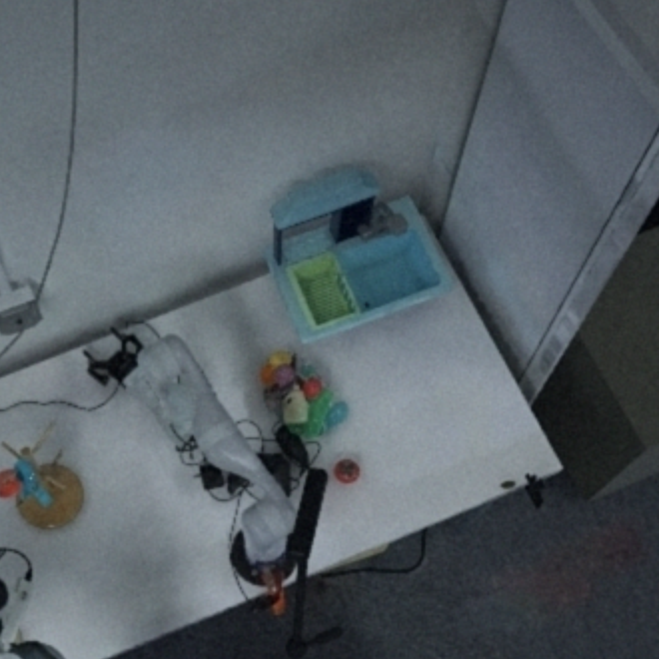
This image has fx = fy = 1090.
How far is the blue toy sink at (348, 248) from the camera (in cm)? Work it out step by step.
Actual size ≈ 40.3 cm
Opposite edges: (273, 279), (421, 220)
Apparent size = √((421 - 273)² + (279 - 220)²) = 159 px
Depth = focal length · actual size / apparent size = 1090 · 40.3 / 159 = 276.3 cm
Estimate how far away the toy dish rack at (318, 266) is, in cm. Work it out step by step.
Actual size ≈ 13.3 cm
Opposite edges: (297, 300), (347, 281)
Apparent size = √((347 - 297)² + (300 - 281)²) = 53 px
Depth = focal length · actual size / apparent size = 1090 · 13.3 / 53 = 273.5 cm
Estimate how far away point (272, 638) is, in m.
3.251
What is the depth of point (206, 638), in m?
3.258
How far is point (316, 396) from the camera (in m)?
2.607
